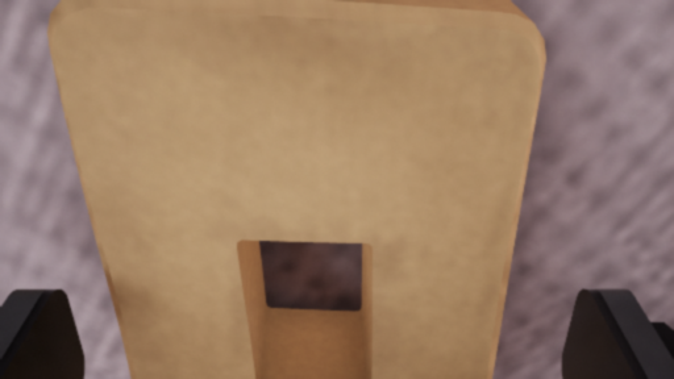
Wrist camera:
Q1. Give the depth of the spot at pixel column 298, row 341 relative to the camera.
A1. 139 millimeters

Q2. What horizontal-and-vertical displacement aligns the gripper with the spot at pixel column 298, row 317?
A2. left by 7 millimeters / down by 25 millimeters

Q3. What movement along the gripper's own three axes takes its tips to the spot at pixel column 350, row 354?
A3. right by 5 millimeters / down by 25 millimeters / forward by 12 millimeters

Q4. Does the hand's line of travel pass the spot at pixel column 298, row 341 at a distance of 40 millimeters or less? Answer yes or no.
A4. yes

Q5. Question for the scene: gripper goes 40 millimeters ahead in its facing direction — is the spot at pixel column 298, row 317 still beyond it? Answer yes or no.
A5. no

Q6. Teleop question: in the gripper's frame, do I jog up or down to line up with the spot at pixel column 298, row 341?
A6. down

